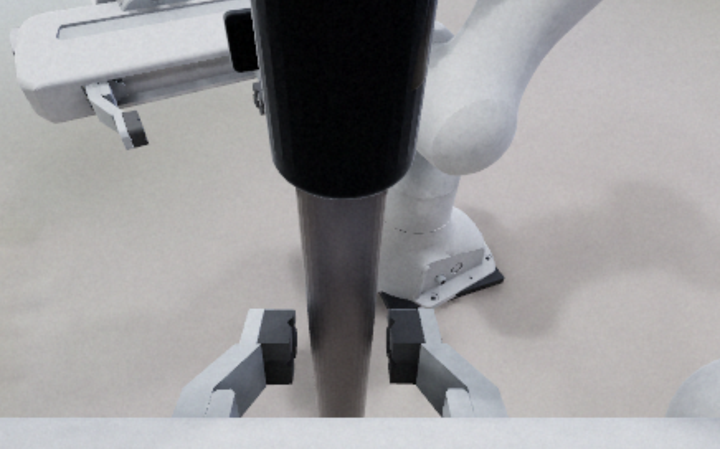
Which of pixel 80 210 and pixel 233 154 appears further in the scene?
pixel 233 154

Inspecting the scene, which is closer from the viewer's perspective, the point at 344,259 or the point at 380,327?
the point at 344,259

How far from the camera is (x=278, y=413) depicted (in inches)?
23.66

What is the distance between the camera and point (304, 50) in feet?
0.206

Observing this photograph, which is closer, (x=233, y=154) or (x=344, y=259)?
(x=344, y=259)

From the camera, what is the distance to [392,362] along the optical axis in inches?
5.43

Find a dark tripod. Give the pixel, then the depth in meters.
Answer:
(367, 18), 0.059 meters

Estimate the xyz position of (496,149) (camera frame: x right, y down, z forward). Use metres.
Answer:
(0.133, -0.074, 0.451)

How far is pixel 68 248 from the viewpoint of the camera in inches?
30.90

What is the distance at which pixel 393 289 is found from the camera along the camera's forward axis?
714mm

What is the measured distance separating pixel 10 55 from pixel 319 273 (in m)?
1.626

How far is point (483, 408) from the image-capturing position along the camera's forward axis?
11.1 centimetres

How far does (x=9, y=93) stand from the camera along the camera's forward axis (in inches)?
44.69

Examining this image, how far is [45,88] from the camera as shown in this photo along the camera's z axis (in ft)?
0.908

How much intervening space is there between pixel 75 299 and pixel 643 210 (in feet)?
3.419

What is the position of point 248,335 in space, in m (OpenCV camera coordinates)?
(-0.033, 0.033, 0.131)

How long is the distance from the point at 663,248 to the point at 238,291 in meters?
0.756

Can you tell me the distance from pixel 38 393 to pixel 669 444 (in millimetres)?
743
